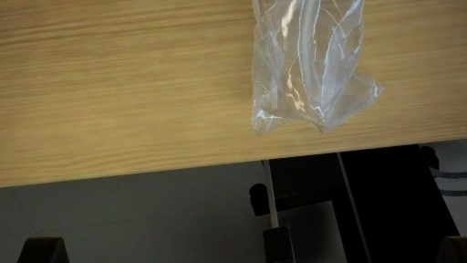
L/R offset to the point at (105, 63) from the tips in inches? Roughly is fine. It's 4 inches to the left.
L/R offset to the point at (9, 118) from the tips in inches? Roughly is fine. It's 7 inches to the left.
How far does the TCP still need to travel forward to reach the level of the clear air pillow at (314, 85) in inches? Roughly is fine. Approximately 7 inches.
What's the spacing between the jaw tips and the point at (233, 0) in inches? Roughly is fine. 10 inches in a straight line.
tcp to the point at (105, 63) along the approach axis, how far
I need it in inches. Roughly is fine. 10 inches ahead.
